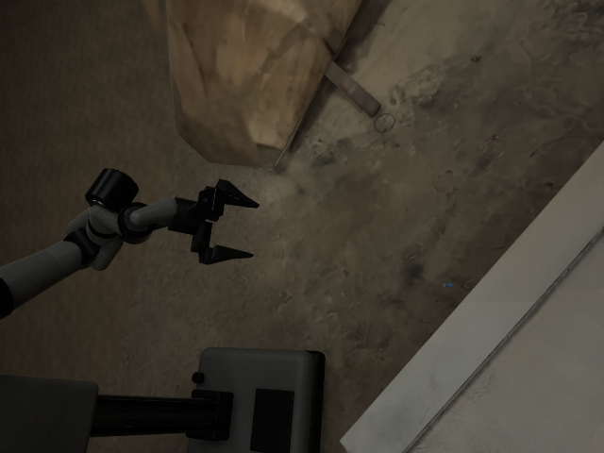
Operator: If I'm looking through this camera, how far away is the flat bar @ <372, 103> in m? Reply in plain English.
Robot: The camera depth at the flat bar @ <372, 103> is 2.07 metres.
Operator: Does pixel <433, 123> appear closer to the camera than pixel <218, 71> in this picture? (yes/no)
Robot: Yes
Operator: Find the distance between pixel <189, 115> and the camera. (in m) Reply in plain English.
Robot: From the lens, pixel <189, 115> is about 2.38 metres away.
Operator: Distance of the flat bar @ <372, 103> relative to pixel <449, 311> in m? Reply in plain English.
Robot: The flat bar @ <372, 103> lies at a distance from pixel <449, 311> of about 0.92 metres.
